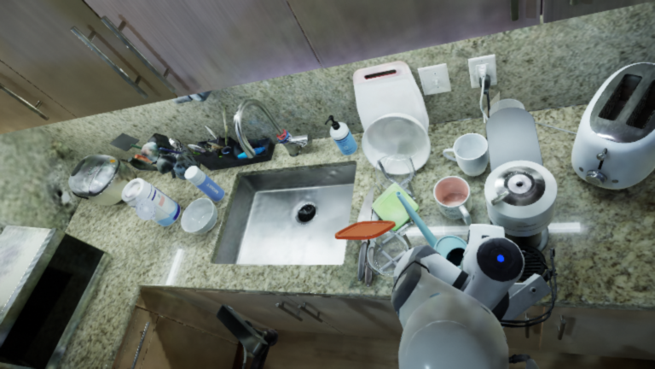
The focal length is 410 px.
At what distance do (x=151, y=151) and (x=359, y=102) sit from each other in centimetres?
78.6

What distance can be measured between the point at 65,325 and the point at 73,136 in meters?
0.837

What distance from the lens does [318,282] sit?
1.261 metres

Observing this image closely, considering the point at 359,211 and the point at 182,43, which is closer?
the point at 182,43

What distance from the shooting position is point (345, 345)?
79.14 inches

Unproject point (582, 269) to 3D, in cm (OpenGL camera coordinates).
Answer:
(62.8, -20.9, -100.2)

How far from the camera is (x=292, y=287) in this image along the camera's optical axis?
128.7 centimetres

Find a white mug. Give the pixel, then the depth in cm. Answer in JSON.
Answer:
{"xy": [467, 153], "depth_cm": 126.2}

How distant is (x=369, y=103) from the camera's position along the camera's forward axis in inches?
51.47

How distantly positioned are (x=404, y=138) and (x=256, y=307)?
0.900 metres

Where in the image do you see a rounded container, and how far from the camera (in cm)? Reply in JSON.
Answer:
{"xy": [89, 175], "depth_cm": 170.3}

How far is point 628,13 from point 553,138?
0.366m

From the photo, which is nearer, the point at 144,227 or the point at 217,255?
the point at 217,255

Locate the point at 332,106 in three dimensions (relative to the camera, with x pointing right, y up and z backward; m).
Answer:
(0.016, 0.270, -1.410)

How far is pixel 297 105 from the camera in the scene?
4.704 ft

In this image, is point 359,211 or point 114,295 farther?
point 114,295

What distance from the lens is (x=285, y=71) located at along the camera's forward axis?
34.72 inches

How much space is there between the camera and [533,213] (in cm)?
82.3

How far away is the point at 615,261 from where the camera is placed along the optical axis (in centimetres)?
98.4
